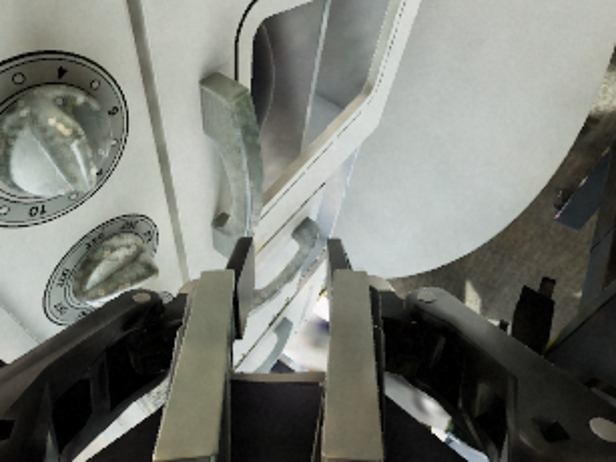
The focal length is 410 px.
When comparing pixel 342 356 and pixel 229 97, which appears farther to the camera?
pixel 229 97

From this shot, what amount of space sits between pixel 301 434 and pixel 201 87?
0.136 m

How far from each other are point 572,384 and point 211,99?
0.150m

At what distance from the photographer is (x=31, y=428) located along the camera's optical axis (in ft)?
0.245

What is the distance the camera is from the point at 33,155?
113 millimetres

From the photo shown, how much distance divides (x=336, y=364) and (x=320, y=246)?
56.9cm

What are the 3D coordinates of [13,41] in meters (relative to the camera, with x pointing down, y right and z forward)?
(-0.048, -0.074, 0.099)

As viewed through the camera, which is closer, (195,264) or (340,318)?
(340,318)

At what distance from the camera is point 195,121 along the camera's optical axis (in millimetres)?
176

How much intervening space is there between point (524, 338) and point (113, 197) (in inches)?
19.92

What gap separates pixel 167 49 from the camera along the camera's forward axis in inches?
5.53

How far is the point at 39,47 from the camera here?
0.346ft

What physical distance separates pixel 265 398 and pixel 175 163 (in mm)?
126

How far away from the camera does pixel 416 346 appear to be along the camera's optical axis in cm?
11.2

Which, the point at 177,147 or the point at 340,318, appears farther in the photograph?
the point at 177,147

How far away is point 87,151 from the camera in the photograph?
0.376 ft

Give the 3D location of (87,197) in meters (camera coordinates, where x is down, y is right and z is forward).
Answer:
(-0.012, -0.082, 0.149)

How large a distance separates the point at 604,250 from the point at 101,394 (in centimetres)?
83.9

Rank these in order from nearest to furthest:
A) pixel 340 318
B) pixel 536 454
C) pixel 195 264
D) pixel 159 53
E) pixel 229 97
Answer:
1. pixel 536 454
2. pixel 340 318
3. pixel 159 53
4. pixel 229 97
5. pixel 195 264

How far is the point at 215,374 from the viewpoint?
0.078m

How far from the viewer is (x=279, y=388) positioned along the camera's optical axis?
8.9 centimetres

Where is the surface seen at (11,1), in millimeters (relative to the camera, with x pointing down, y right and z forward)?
(-55, -71, 94)

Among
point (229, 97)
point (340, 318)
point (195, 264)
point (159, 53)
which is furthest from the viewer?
point (195, 264)
